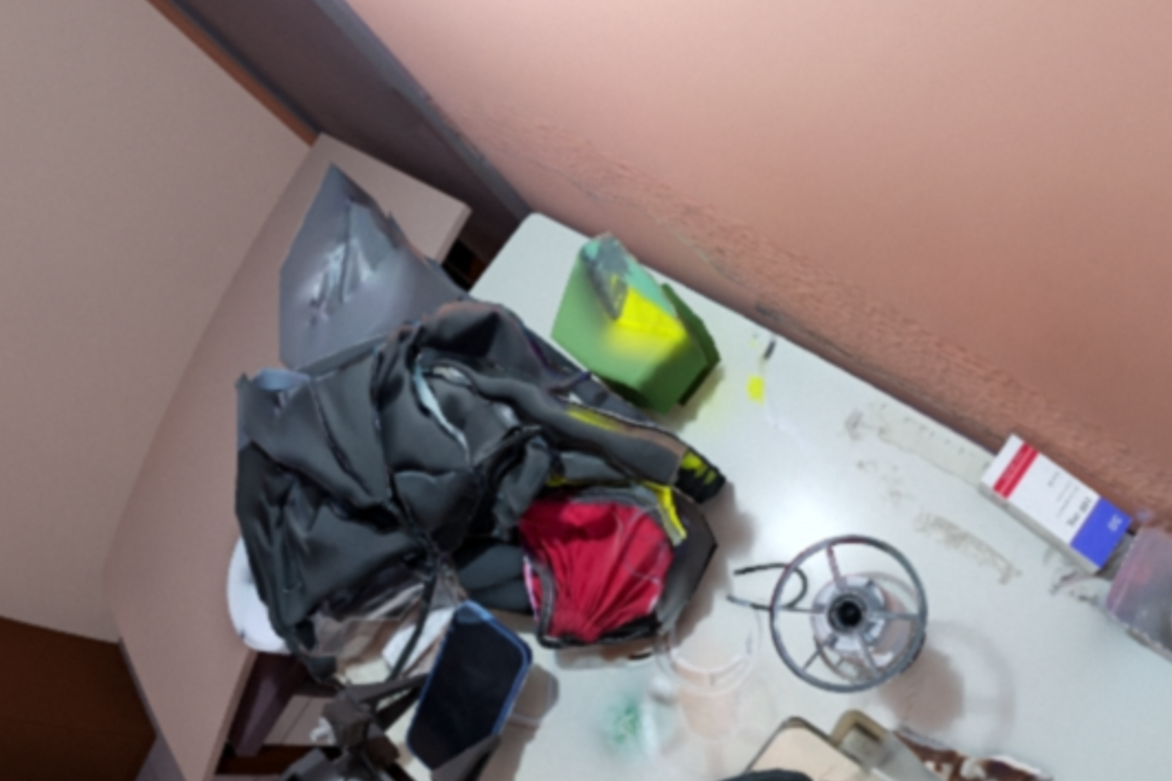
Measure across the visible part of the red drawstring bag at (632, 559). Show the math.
Real size ≈ 15.3 cm
Endpoints: (523, 569), (714, 553)
Size in the image = √((714 - 523)² + (569 - 553)²) = 192 px
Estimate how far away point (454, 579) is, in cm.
63.6
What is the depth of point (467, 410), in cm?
48.8
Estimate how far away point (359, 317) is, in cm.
62.5
